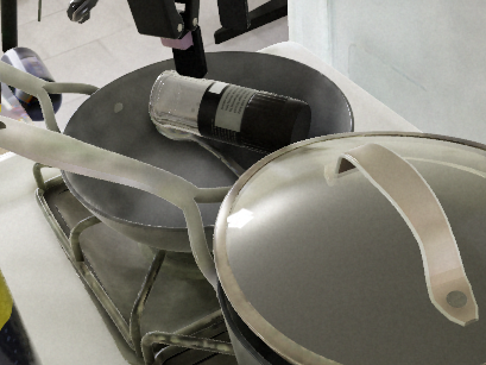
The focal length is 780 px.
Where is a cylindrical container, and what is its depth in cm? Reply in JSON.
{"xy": [177, 111], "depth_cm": 57.0}
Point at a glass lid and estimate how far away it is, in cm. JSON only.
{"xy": [409, 310], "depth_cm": 31.6}
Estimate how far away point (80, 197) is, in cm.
50.0
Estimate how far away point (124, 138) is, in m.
0.605
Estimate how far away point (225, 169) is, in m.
0.568
